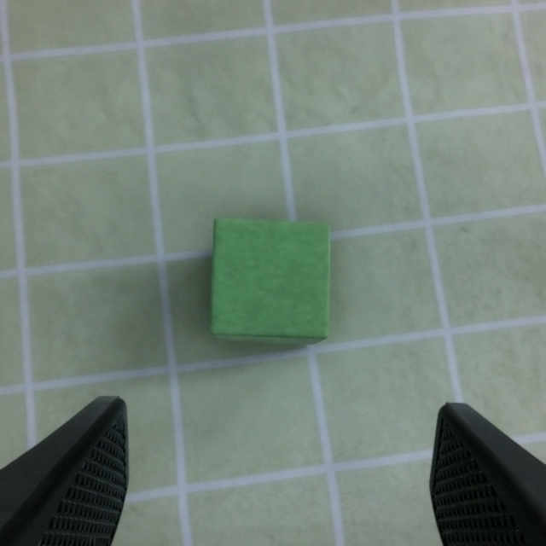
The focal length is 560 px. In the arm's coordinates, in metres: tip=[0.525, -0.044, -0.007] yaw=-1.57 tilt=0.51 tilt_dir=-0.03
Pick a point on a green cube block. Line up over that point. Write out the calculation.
Green cube block: at (291, 285)
Spot straight below the gripper: (267, 408)
Error right in the image ≈ 0.005 m
Error up in the image ≈ 0.037 m
Image right, in the arm's axes = (cos(yaw), sin(yaw)) = (cos(-1.57), sin(-1.57)) = (0.001, -1.000)
Image up, in the arm's axes = (-sin(yaw), cos(yaw)) = (1.000, 0.001)
Move = error right × image right + error up × image up = 0.005 × (0.001, -1.000) + 0.037 × (1.000, 0.001) = (0.037, -0.005) m
Target = tip + move = (0.525, -0.044) + (0.037, -0.005) = (0.562, -0.049) m
Distance to move = √(0.037² + (-0.005)²) = 0.037 m
Lined up already (within 0.02 m)? 0.037 ≥ 0.02, so no
